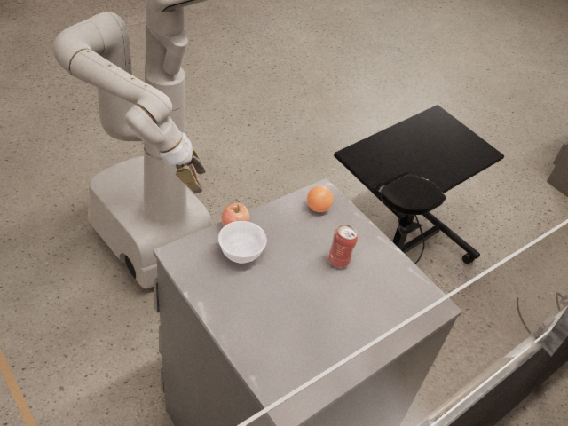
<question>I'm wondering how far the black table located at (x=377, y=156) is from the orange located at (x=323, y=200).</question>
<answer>2.4 feet.</answer>
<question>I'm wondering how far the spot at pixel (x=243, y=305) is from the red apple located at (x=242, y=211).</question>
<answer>0.9 feet.</answer>
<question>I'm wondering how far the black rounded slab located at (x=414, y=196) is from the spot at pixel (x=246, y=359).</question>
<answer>3.5 feet.</answer>
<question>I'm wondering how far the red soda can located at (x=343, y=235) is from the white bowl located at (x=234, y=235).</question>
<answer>1.0 feet.</answer>
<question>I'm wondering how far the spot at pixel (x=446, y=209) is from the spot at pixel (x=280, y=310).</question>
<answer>6.2 feet.</answer>
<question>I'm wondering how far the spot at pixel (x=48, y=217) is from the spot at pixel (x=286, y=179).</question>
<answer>3.9 feet.</answer>
